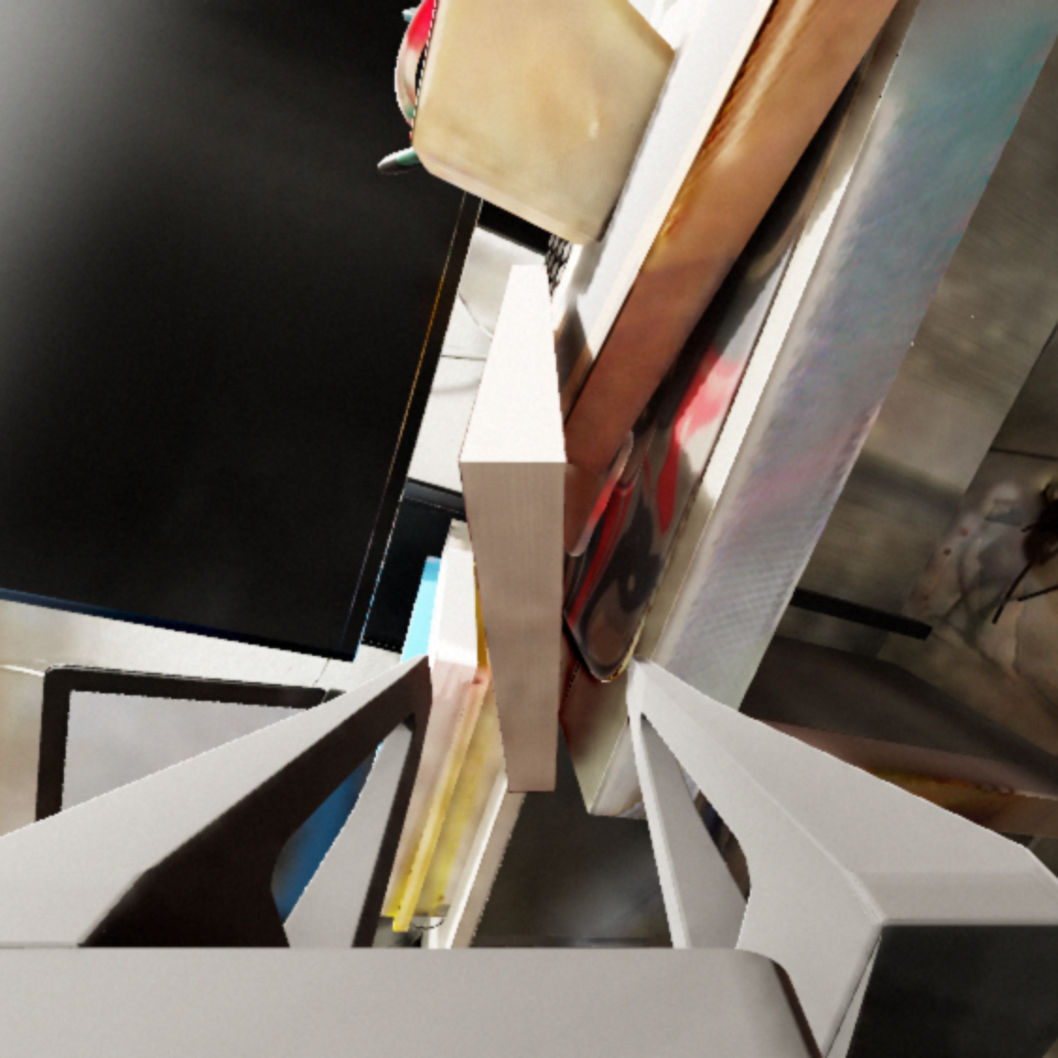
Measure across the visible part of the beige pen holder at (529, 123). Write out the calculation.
Actual span ≈ 12.9 cm
Edges: (402, 44), (642, 138)
Span in the image = √((642 - 402)² + (138 - 44)²) = 258 px
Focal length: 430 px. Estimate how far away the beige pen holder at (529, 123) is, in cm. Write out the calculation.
Distance from the camera = focal length · actual span / span in the image = 430 · 12.9 / 258 = 21.5 cm
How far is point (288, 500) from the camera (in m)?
0.36
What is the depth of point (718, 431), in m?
0.15
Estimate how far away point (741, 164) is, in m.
0.13
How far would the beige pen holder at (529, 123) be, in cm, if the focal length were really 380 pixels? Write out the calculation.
Distance from the camera = focal length · actual span / span in the image = 380 · 12.9 / 258 = 19.0 cm
